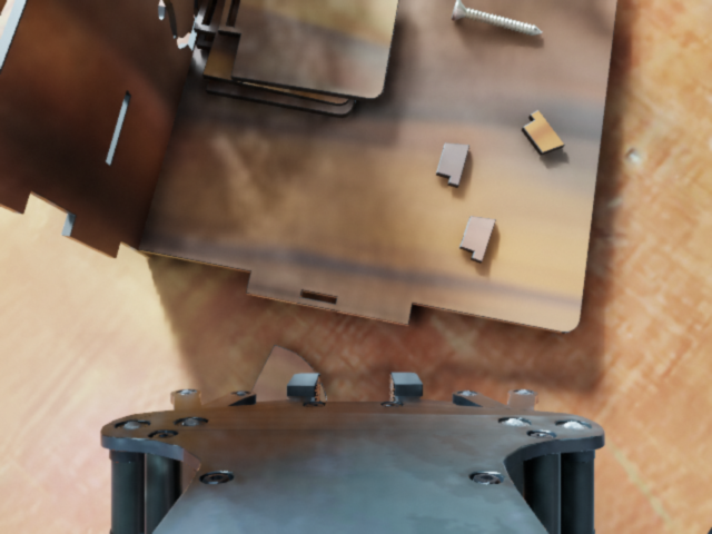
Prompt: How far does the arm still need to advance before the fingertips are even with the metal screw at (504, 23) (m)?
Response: 0.063

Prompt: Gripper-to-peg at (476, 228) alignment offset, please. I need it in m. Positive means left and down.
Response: (-0.046, -0.055)

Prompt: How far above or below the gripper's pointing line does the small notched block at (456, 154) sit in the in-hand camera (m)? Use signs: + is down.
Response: -0.084

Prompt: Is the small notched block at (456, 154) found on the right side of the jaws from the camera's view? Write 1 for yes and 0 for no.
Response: 1

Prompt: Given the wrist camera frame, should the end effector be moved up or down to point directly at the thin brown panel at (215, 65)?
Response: up

